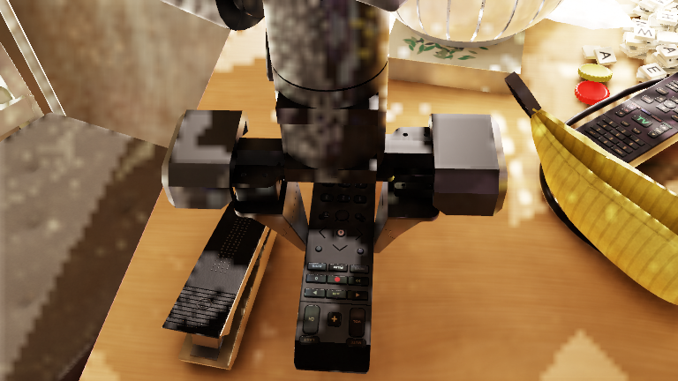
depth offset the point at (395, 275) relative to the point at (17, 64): -0.94 metres
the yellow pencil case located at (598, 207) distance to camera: 0.43 metres
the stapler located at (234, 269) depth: 0.40 metres
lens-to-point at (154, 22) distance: 1.26 metres
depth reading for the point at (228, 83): 0.61 metres
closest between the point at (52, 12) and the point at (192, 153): the point at (192, 153)
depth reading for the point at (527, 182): 0.51 metres
